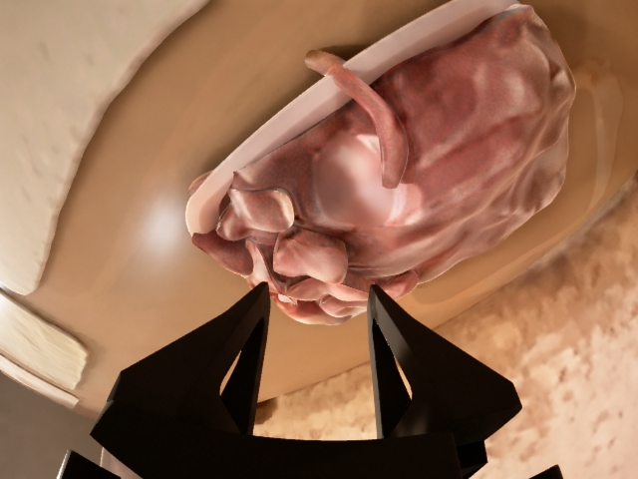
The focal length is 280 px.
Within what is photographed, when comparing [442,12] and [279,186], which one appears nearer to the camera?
[442,12]

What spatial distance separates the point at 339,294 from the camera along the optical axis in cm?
14.8

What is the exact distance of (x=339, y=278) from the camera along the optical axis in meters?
0.13

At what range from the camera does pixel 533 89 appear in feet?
0.24

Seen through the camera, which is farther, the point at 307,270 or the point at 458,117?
the point at 307,270

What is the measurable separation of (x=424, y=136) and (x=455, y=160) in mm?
15

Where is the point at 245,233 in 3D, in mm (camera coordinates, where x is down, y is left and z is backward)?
(-3, 37, -138)

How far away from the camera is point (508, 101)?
7.8cm

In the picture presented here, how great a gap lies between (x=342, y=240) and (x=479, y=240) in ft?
0.30

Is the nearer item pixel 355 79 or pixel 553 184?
pixel 355 79

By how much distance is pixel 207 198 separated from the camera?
12.2 centimetres

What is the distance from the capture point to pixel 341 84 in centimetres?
9.3

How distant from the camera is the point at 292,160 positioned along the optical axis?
119 mm

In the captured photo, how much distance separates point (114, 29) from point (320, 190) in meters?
0.12

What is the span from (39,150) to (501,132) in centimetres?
22.7

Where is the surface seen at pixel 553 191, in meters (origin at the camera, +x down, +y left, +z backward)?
(-0.031, -0.148, -0.131)

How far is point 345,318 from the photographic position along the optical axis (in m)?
0.19
